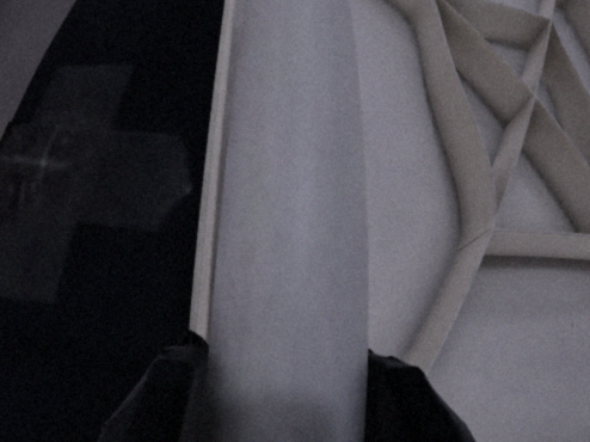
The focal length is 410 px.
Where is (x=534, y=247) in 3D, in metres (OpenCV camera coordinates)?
(0.133, 0.012, 0.204)

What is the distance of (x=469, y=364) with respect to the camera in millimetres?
191

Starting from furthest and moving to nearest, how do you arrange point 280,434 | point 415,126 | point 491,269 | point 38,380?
point 415,126 > point 491,269 > point 38,380 > point 280,434

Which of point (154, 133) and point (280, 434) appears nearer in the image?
point (280, 434)

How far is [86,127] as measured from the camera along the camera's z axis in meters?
0.23

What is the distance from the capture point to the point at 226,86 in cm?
23.9

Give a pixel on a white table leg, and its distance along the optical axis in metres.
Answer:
(294, 284), 0.083 metres

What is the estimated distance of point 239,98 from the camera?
0.342ft

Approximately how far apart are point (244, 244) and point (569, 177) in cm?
22.9

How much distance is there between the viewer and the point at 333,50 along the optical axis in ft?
0.34

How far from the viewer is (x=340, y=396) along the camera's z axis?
80mm

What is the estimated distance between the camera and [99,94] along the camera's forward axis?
237 mm

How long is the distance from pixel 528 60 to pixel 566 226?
5.42 inches

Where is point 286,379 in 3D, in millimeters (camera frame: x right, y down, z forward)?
(-1, 31, 77)

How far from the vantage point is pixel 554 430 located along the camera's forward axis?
0.18 metres

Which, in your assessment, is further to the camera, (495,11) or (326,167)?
(495,11)

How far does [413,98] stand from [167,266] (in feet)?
0.59

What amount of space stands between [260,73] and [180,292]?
12.9 cm
